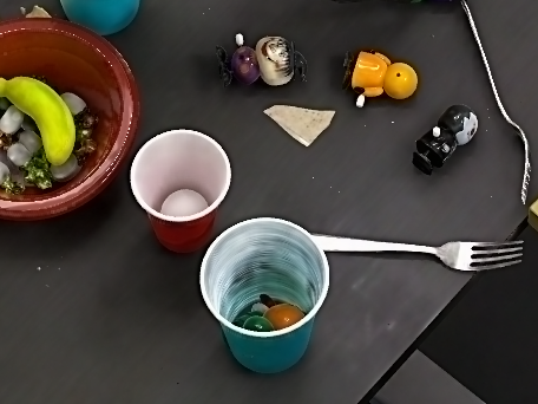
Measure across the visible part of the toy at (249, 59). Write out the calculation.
Real size ≈ 6.9 cm
Edges: (218, 62), (303, 56)
Size in the image = √((303 - 218)² + (62 - 56)²) = 85 px
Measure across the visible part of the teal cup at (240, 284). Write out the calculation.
Real size ≈ 9.3 cm
Edges: (200, 269), (316, 312)
Size in the image = √((316 - 200)² + (312 - 269)²) = 124 px
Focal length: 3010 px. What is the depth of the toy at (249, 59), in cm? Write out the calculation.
Depth = focal length × real size / size in the image = 3010 × 6.9 / 85 = 244.3 cm
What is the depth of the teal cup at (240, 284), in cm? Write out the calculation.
Depth = focal length × real size / size in the image = 3010 × 9.3 / 124 = 225.8 cm
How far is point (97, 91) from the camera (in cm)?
243.6
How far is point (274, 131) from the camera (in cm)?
244.5
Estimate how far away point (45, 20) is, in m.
2.438
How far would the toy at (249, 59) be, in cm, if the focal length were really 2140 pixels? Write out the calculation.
Depth = focal length × real size / size in the image = 2140 × 6.9 / 85 = 173.7 cm
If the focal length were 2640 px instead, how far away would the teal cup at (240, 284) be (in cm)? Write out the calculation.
Depth = focal length × real size / size in the image = 2640 × 9.3 / 124 = 198.0 cm
